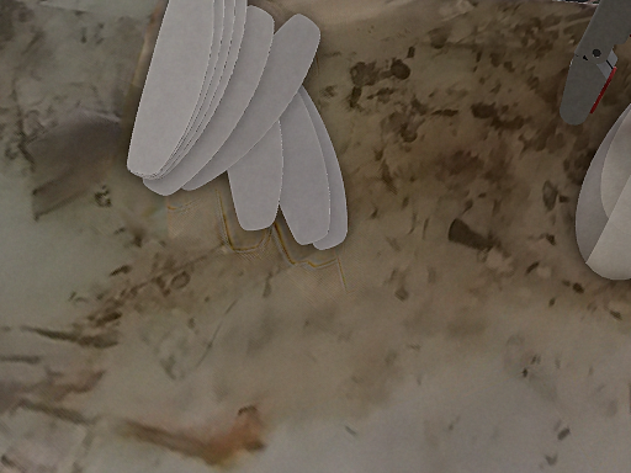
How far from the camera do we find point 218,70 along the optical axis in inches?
52.12

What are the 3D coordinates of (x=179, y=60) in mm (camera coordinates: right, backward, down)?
(-95, -1327, -122)

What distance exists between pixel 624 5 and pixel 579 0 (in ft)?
3.278

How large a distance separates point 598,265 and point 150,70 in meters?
0.338

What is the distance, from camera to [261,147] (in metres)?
1.323

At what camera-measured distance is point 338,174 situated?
1.323 metres

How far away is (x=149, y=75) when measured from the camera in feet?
4.362

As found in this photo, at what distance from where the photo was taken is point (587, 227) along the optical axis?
4.319 feet

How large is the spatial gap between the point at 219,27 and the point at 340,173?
0.132 m

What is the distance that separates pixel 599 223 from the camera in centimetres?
131.1

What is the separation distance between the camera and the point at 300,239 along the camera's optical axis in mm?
1316

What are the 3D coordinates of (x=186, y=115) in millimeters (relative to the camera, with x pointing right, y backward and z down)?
(-89, -1318, -84)

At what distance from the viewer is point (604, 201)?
1.310 m

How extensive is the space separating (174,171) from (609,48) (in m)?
0.308
